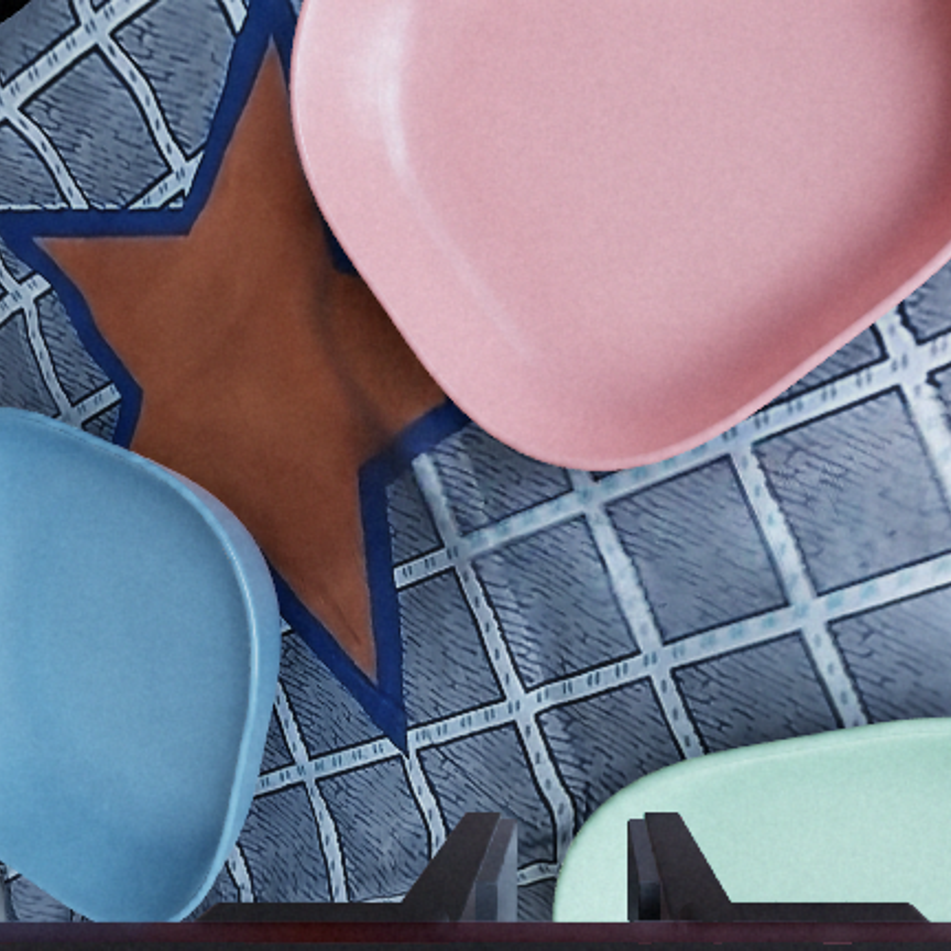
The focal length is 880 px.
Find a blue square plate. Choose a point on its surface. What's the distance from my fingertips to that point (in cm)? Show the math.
Where the fingertips would meet: pixel (572, 895), depth ≈ 15.6 cm
Blue square plate: pixel (67, 593), depth ≈ 29.1 cm
Ahead = object depth - fingertip depth = 29.1 - 15.6 = 13.5 cm
Right of the fingertips ≈ -17.0 cm
Down from the fingertips ≈ -3.6 cm
Straight-line distance = sqrt(ahead^2 + right^2 + down^2) = sqrt(13.5^2 + (-17.0)^2 + (-3.6)^2) = 22.0 cm
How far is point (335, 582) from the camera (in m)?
0.250
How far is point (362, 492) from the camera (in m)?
0.241
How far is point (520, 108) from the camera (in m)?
0.212
